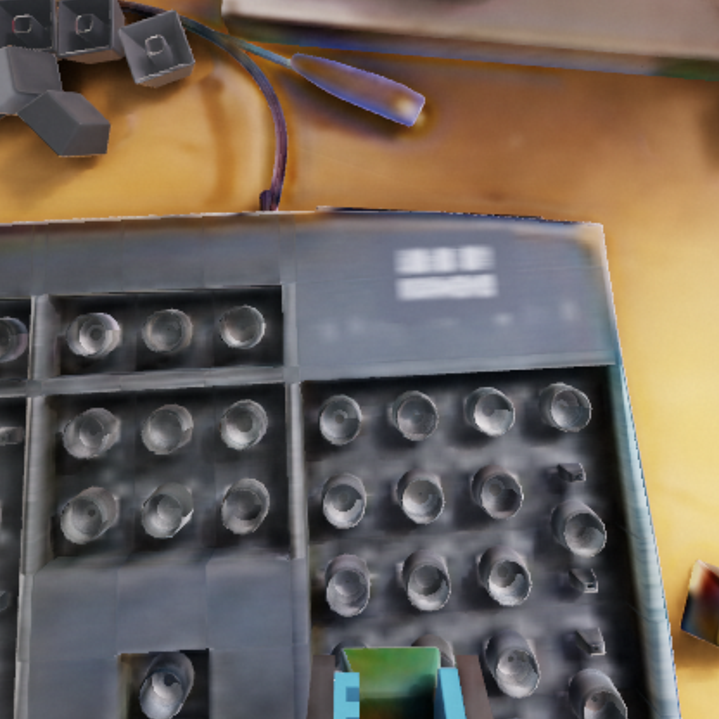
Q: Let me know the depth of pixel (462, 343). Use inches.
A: The depth is 5.5 in.
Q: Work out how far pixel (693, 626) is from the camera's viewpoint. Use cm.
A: 16.6 cm.
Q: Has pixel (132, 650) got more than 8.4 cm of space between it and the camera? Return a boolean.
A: true
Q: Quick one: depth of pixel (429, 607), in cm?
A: I'd estimate 15.1 cm.
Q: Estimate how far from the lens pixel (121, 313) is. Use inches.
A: Looks like 5.8 in.
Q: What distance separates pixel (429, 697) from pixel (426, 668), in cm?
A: About 0.5 cm apart.
